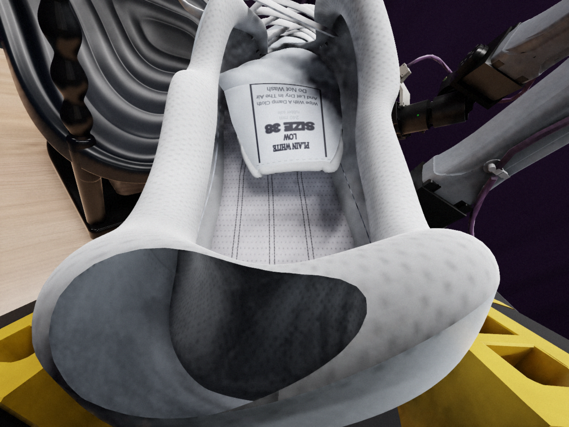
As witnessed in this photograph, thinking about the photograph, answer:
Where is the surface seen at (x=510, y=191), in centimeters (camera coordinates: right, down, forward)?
(109.1, -10.8, 101.6)

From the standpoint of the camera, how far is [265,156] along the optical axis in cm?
9.4

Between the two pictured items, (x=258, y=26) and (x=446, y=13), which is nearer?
(x=258, y=26)

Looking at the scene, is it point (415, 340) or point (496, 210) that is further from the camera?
point (496, 210)

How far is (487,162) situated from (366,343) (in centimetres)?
28.9

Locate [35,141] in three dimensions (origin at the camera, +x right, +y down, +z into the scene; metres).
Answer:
(-0.295, -0.086, 0.250)

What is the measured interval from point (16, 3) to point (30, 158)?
6.18 inches

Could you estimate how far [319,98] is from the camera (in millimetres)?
104

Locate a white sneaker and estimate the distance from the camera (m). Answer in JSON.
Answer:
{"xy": [261, 208], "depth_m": 0.115}

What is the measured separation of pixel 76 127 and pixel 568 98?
36.4cm

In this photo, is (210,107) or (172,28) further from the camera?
(172,28)

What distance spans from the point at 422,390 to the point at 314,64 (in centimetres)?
12.9

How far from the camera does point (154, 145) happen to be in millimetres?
192

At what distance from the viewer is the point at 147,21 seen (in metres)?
0.222

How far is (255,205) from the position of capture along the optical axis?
11.6 centimetres

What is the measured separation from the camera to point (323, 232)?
106 millimetres

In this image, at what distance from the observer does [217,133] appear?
142 mm

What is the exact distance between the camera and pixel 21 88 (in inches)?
5.36
